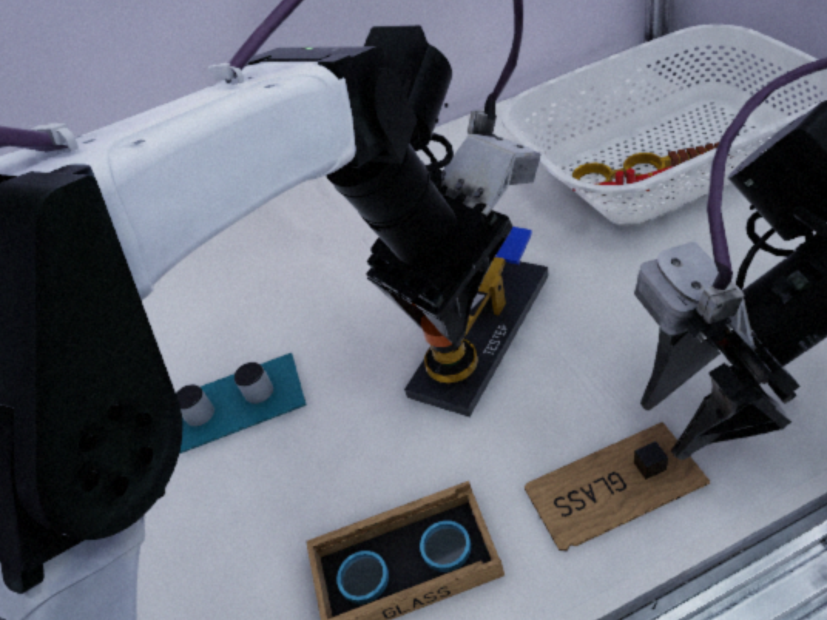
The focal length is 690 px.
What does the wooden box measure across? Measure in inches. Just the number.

3.1

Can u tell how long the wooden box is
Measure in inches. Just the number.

5.5

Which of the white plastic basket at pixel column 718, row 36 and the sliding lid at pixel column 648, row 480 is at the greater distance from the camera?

white plastic basket

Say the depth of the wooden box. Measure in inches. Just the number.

19.9

